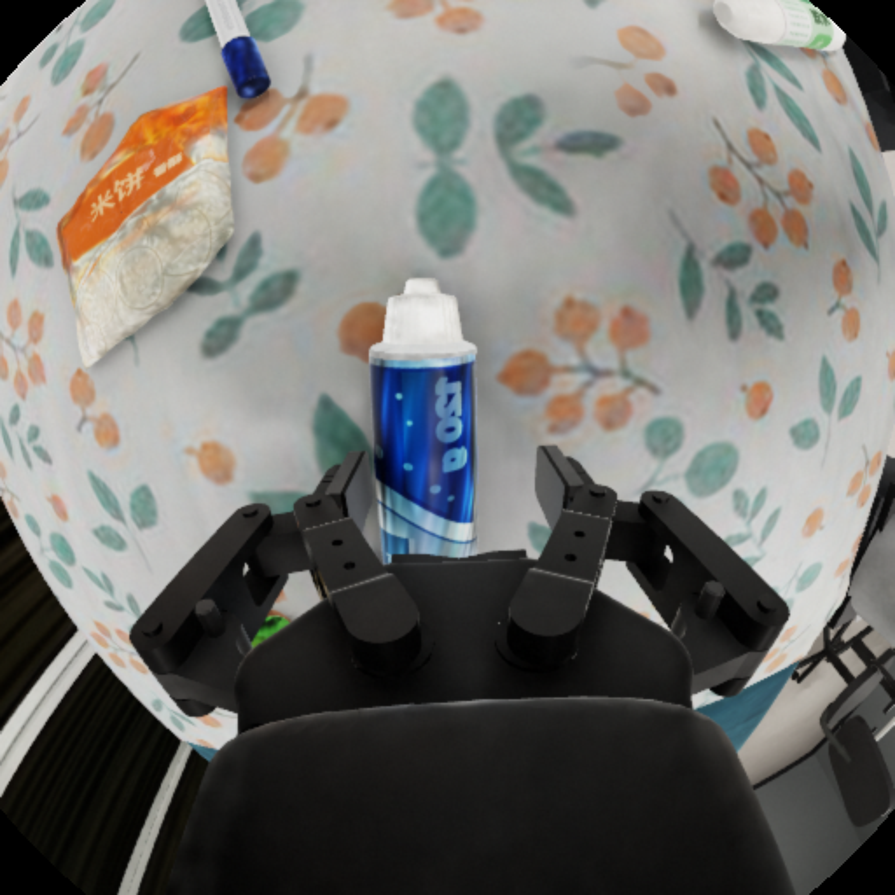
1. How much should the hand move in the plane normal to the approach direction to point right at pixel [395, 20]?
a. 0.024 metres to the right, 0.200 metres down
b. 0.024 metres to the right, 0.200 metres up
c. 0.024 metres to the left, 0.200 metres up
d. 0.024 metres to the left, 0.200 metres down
c
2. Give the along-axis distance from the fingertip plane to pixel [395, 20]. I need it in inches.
0.8 inches.
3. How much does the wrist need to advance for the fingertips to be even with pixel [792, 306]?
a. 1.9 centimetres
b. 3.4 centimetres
a
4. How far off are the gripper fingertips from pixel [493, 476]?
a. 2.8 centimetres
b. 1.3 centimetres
a
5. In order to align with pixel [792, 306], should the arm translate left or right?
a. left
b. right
b
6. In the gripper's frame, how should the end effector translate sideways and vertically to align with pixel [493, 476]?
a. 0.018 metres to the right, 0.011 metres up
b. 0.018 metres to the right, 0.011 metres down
b
